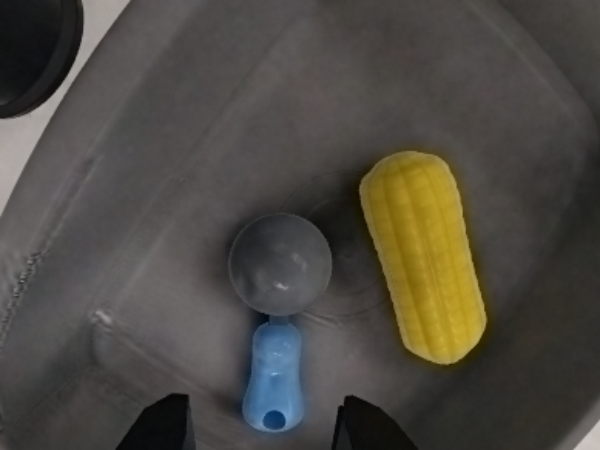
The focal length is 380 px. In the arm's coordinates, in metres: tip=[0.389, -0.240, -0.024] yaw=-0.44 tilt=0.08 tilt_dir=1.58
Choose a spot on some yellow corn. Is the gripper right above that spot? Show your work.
Yellow corn: at (440, 264)
Going straight down, the gripper lands at: (264, 357)
Offset right in the picture: about 0.052 m
Offset up in the picture: about 0.039 m
Picture right, in the arm's axes = (cos(yaw), sin(yaw)) = (cos(-0.44), sin(-0.44)) = (0.905, -0.426)
Picture up, in the arm's axes = (-sin(yaw), cos(yaw)) = (0.426, 0.905)
Move = offset right * picture right + offset up * picture up = 0.052 * (0.905, -0.426) + 0.039 * (0.426, 0.905) = (0.064, 0.013) m
Target = tip + move = (0.389, -0.240) + (0.064, 0.013) = (0.453, -0.227) m
Length of the move = sqrt(0.064^2 + 0.013^2) = 0.065 m
Lined up (within 0.02 m)? 0.065 >= 0.02, so no
